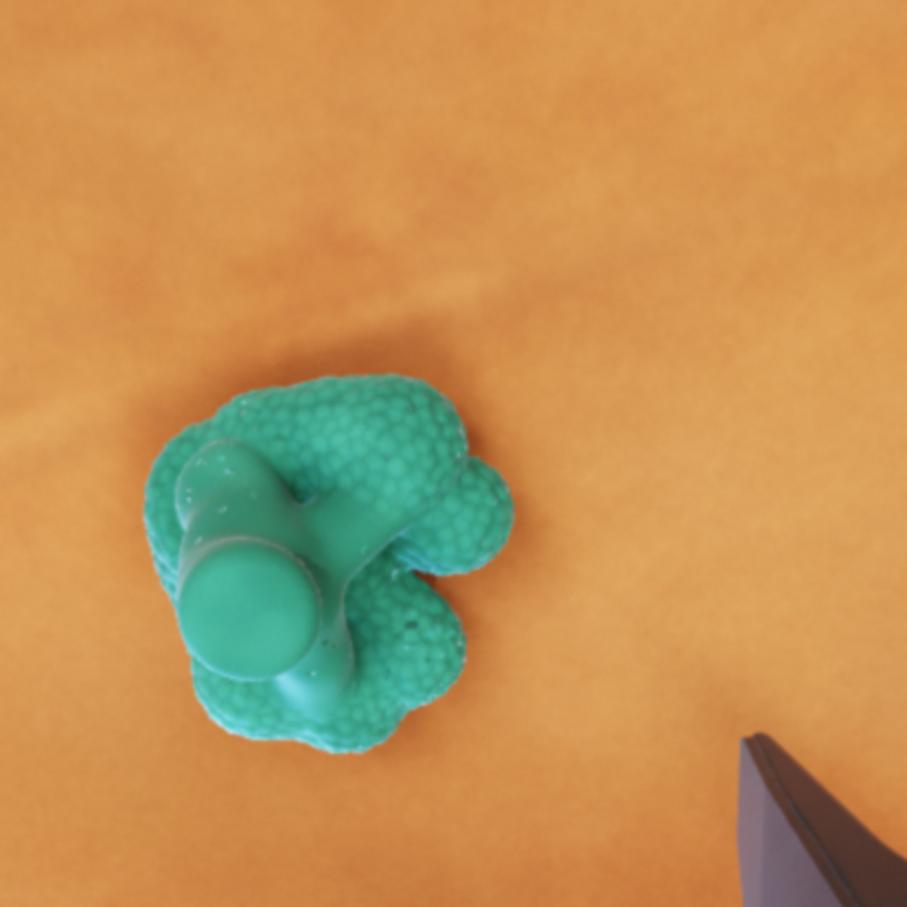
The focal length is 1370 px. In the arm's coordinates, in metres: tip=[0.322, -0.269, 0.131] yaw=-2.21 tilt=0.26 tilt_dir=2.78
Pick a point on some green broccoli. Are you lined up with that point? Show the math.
Green broccoli: pixel (327, 572)
Where the gripper would land: (376, 553)
Gap right in the image ~ -0.006 m
Gap up in the image ~ 0.004 m
Image right, in the arm's axes = (cos(yaw), sin(yaw)) = (cos(-2.21), sin(-2.21)) = (-0.597, -0.803)
Image up, in the arm's axes = (-sin(yaw), cos(yaw)) = (0.803, -0.597)
Move = gap right * image right + gap up * image up = -0.006 * (-0.597, -0.803) + 0.004 * (0.803, -0.597) = (0.007, 0.002) m
Goal = tip + move = (0.322, -0.269) + (0.007, 0.002) = (0.329, -0.267) m
Distance to move = sqrt(0.007**2 + 0.002**2) = 0.007 m
Lined up (within 0.02 m)? 0.007 < 0.02, so yes
